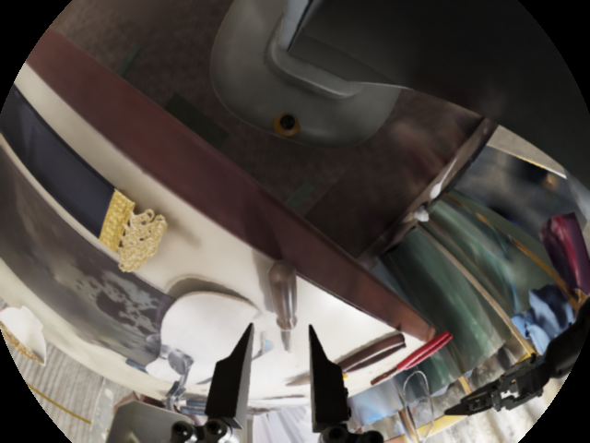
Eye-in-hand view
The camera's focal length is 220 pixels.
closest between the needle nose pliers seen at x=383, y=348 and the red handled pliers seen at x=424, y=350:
The needle nose pliers.
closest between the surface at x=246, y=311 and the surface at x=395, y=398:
The surface at x=246, y=311.
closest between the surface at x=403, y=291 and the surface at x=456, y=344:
The surface at x=456, y=344.
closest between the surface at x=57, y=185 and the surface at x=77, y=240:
The surface at x=57, y=185.
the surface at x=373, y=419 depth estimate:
30.3 cm.
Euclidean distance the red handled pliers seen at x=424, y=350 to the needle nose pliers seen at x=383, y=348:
12.6 cm.
